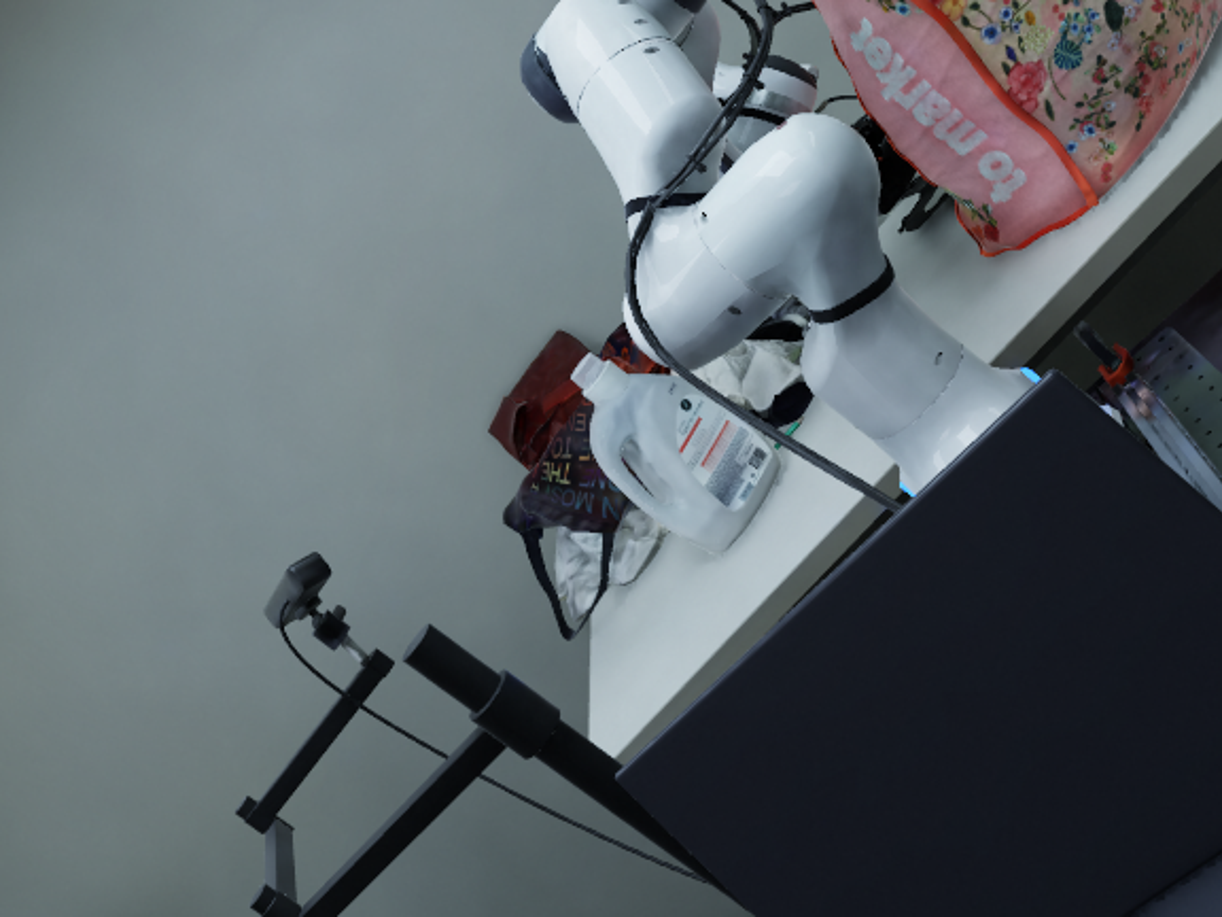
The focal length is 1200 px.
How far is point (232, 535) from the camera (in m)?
2.27
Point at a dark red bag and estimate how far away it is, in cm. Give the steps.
Location: (578, 504)
Endpoints: (522, 484), (613, 541)
Span in pixels = √((613 - 522)² + (541 - 484)²) = 107 px
Physical span ≈ 16.8 cm
Distance from the camera = focal length × physical span / span in pixels = 1200 × 16.8 / 107 = 188.4 cm
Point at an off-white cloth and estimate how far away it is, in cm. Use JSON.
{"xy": [777, 376], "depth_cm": 171.7}
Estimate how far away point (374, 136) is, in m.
2.02
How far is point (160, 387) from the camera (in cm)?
219.0
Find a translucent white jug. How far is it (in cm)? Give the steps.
Location: (684, 455)
Endpoints: (583, 390), (756, 509)
Span in pixels = √((756 - 583)² + (509 - 390)²) = 210 px
Physical span ≈ 27.8 cm
Distance from the camera = focal length × physical span / span in pixels = 1200 × 27.8 / 210 = 158.9 cm
